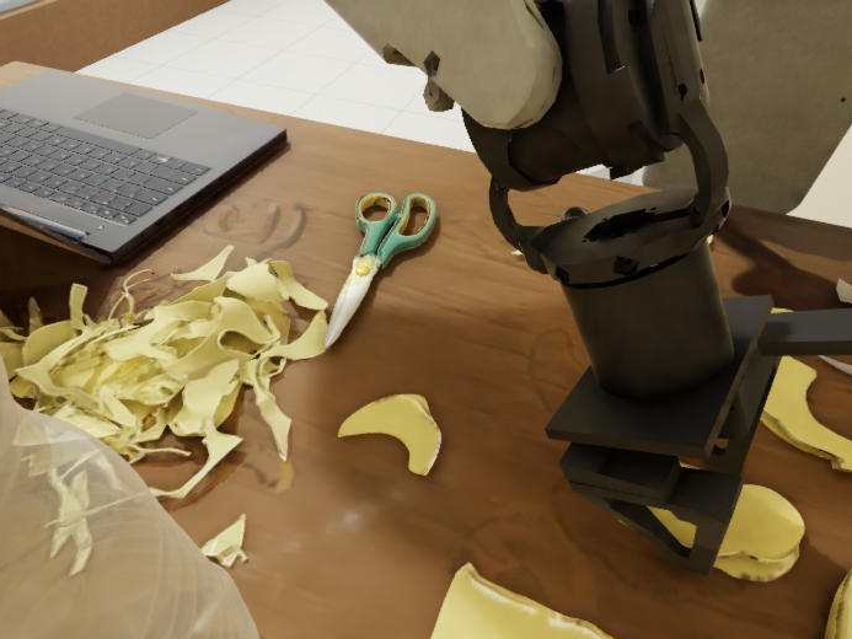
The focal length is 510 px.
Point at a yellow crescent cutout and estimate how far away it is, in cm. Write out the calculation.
Pixel: (384, 414)
Edge pixels: (361, 408), (440, 444)
Apparent span = sqrt((440 - 361)^2 + (444 - 408)^2) = 87 px
True span ≈ 5.5 cm
Distance = focal length * true span / apparent span = 510 * 5.5 / 87 = 32.2 cm
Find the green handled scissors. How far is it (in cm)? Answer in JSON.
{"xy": [349, 305], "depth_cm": 36.9}
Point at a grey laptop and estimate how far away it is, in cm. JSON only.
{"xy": [102, 144], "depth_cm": 49.8}
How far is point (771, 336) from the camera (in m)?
0.18
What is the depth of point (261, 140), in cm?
51.3
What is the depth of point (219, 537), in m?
0.26
